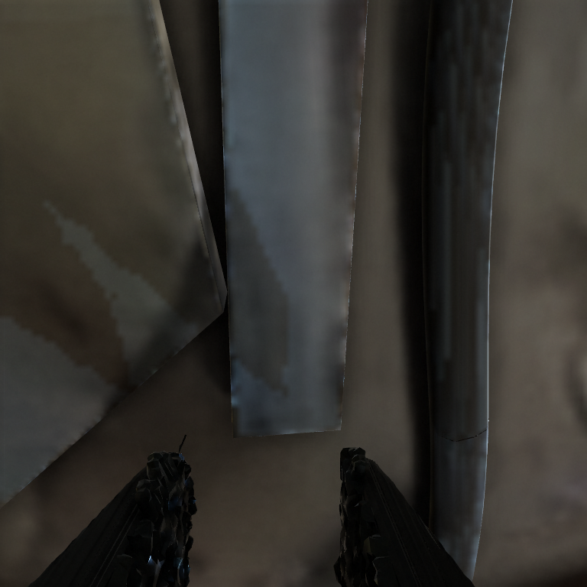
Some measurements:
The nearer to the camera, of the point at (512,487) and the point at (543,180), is the point at (543,180).
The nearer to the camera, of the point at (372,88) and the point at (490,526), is the point at (372,88).
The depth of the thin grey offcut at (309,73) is 0.082 m.
